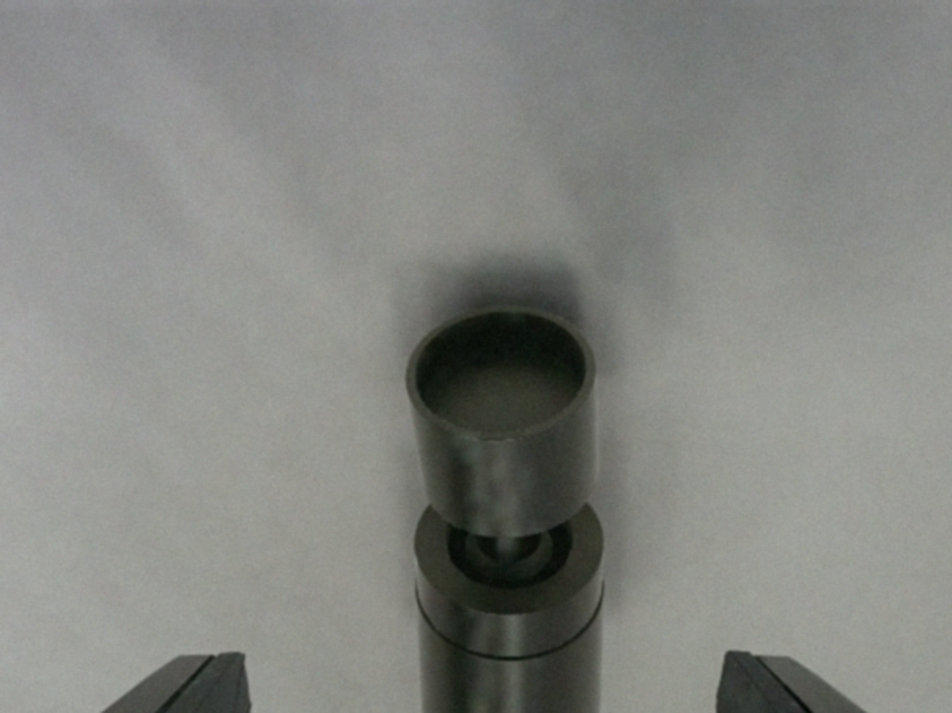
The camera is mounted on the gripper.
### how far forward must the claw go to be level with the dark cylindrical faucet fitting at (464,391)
1.8 inches

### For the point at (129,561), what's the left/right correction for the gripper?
2.1 inches to the left

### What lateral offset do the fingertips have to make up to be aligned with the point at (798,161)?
1.5 inches to the right

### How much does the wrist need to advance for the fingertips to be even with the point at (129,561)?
2.1 inches

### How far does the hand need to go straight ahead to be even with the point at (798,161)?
2.3 inches

